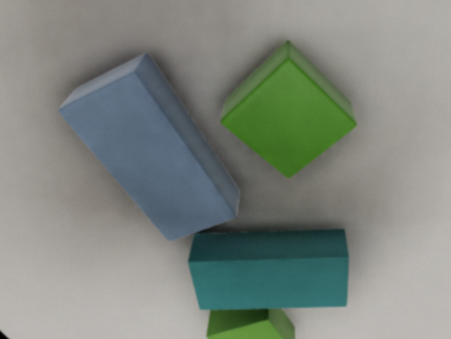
Query: Can you estimate how wide the small green block @ 277,126 actually is?
Result: 3.1cm
Query: Would a ruler show the light blue block @ 121,102 as wider than 5.9cm? Answer yes or no.
Result: No
Query: In terms of depth, which comes first from the camera: the small green block @ 277,126 or the teal block @ 308,279?
Result: The small green block
Query: Roughly how long would you say the light blue block @ 121,102 is?
Result: 5.9cm
Query: What length does the teal block @ 308,279 have?
Result: 5.8cm
Query: gripper aperture needed for the teal block @ 308,279?
Result: 3.1cm
Query: I want to know how far the light blue block @ 121,102 is from the camera.
Result: 12.7cm
